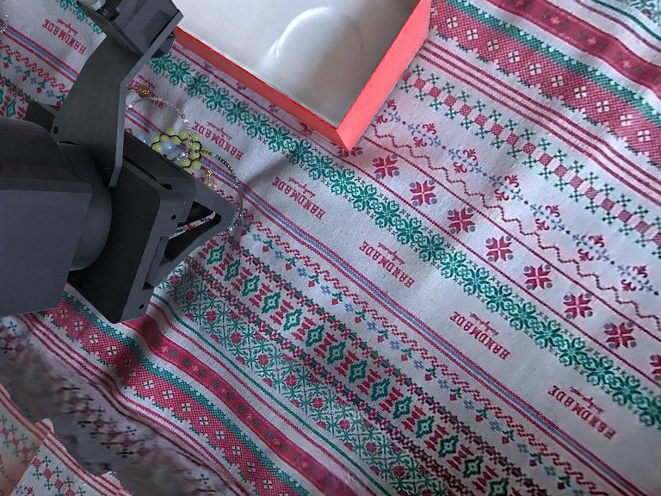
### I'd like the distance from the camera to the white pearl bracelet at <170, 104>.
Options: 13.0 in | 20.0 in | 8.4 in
13.0 in

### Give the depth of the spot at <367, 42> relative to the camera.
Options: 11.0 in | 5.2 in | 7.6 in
11.0 in

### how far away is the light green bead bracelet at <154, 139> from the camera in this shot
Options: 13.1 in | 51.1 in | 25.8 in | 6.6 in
13.1 in

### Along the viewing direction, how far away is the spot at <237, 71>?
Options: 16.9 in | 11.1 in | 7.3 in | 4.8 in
11.1 in

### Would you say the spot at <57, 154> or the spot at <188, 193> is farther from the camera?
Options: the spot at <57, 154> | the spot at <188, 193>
the spot at <188, 193>

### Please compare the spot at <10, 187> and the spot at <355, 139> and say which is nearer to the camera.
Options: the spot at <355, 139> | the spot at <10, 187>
the spot at <10, 187>

